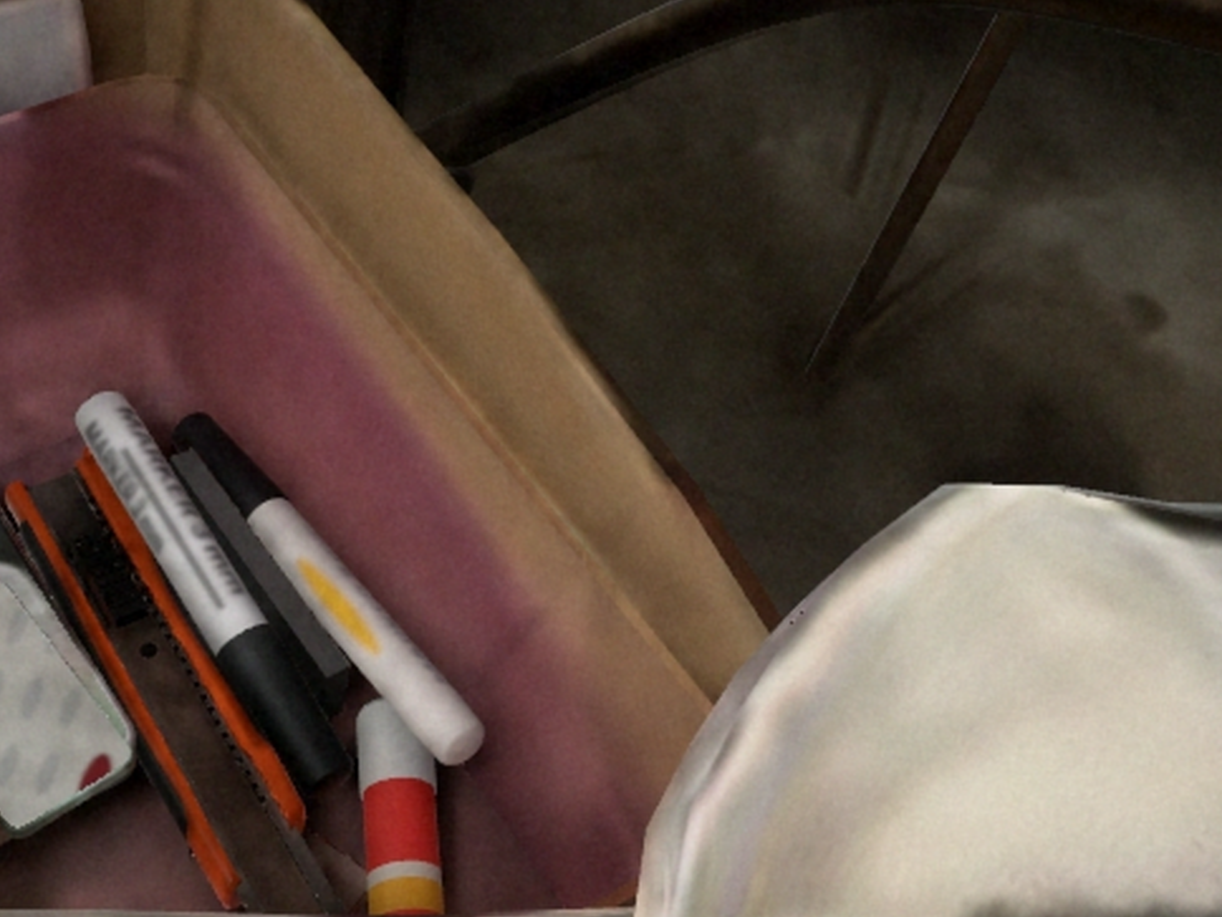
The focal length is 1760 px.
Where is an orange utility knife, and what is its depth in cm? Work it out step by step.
Position in the image: (135, 599)
Edges: (133, 724), (224, 671)
Apparent span = √((224 - 133)² + (724 - 671)²) = 105 px
True span ≈ 2.7 cm
Distance from the camera = focal length × true span / apparent span = 1760 × 2.7 / 105 = 45.3 cm
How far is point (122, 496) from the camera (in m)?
0.468
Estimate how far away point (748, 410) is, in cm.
107.1
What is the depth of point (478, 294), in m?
0.391
